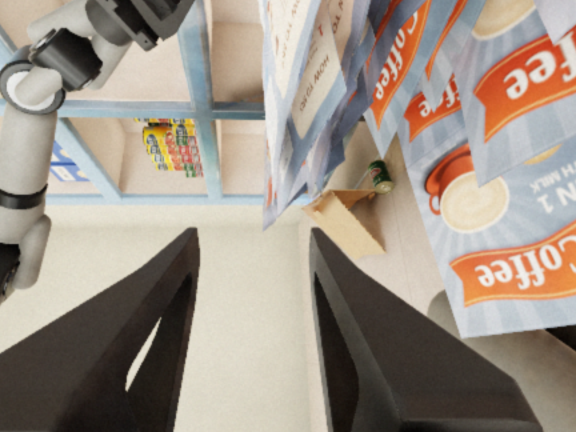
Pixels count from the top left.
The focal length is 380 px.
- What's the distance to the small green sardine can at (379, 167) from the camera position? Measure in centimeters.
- 105.6 cm
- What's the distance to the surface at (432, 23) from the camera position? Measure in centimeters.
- 18.7 cm
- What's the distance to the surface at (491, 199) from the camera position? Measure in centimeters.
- 23.2 cm
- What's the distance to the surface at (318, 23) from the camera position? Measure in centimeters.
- 14.7 cm
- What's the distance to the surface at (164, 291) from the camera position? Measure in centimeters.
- 9.1 cm
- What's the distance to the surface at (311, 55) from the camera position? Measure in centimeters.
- 15.3 cm
